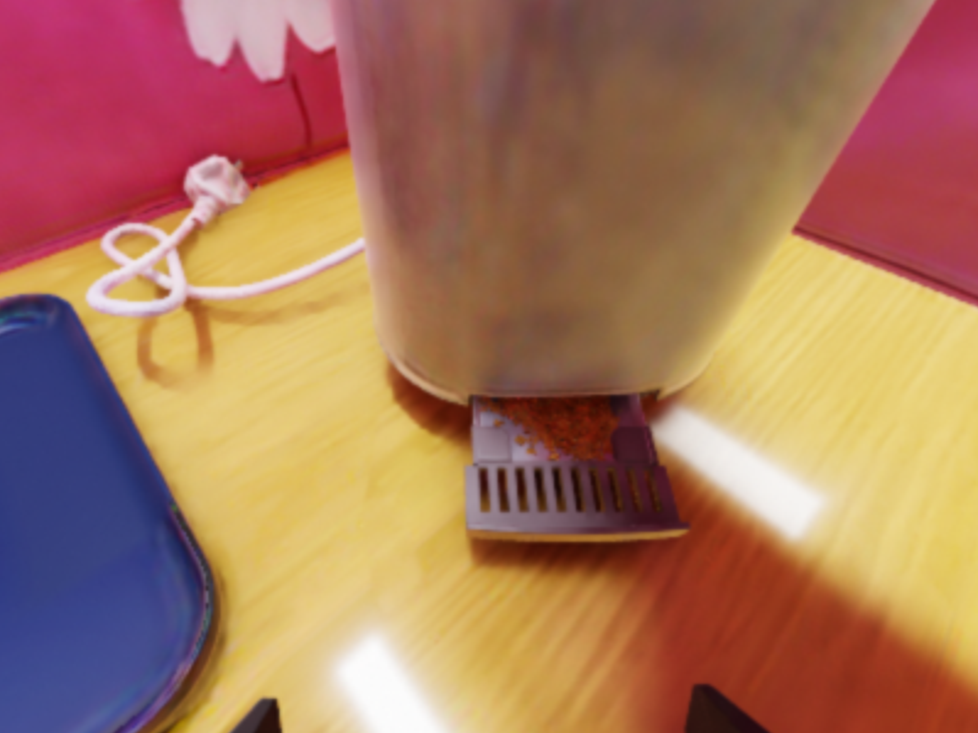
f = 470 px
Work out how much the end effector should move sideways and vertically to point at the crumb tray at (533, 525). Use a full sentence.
Pointing the fingers straight at the crumb tray at (533, 525) calls for a shift of 0.8 in right and 0.2 in up.
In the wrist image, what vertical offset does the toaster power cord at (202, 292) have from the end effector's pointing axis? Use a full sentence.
In the tool frame, the up-or-down offset from the tool line to the toaster power cord at (202, 292) is 2.5 in up.
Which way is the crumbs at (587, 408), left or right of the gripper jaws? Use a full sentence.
To reach the crumbs at (587, 408), the hand has to go right.
